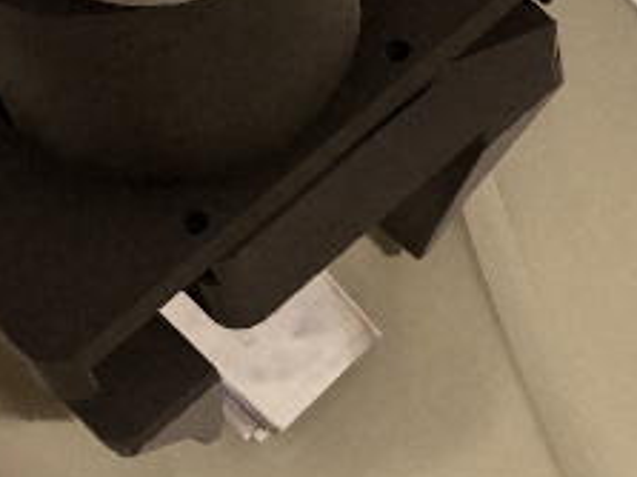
Operator: How much distance separates the camera from the point at (195, 98)? Use a full sentence.
Robot: The z-distance from the camera to the point at (195, 98) is 357 millimetres.
Operator: Say which is nearer to the lens: the point at (184, 361) or the point at (192, 9). Use a full sentence.
Robot: Of the two, the point at (184, 361) and the point at (192, 9), the one nearest the camera is the point at (192, 9).
Operator: If you measured straight from the point at (244, 224) to the point at (192, 9) with a ruler, what would you get? Use a full sentence.
Robot: Measured in 3D, the distance from the point at (244, 224) to the point at (192, 9) is 44 millimetres.
Operator: distance the point at (269, 355) and the point at (29, 232)
Use a full sentence.
Robot: The actual distance between the point at (269, 355) and the point at (29, 232) is close to 104 millimetres.
Operator: What's the camera depth reading for the point at (435, 129)? Use a full sentence.
Robot: The camera sees the point at (435, 129) at a depth of 397 millimetres.
Operator: If I'm looking through this camera, how far away is the point at (29, 232)? Use a full sentence.
Robot: From where the picture was taken, the point at (29, 232) is about 376 millimetres away.
